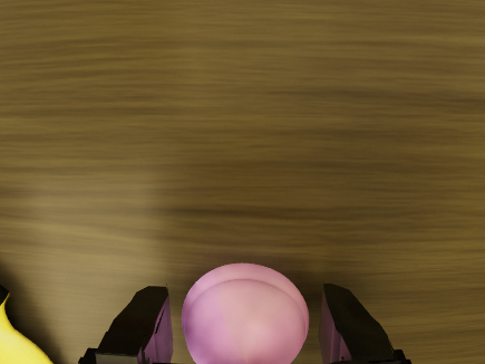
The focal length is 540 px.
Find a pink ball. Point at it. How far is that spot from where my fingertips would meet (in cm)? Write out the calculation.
Where the fingertips would meet: pixel (247, 314), depth ~ 18.5 cm
Pink ball: pixel (254, 327), depth ~ 15.5 cm
Forward = object depth - fingertip depth = 15.5 - 18.5 = -3.0 cm
Right of the fingertips ~ 0.3 cm
Down from the fingertips ~ -0.7 cm
Total distance = sqrt(forward**2 + right**2 + down**2) = sqrt((-3.0)**2 + 0.3**2 + (-0.7)**2) = 3.1 cm
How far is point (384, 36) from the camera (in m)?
0.178
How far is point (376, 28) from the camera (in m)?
0.177
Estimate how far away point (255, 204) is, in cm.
18.8
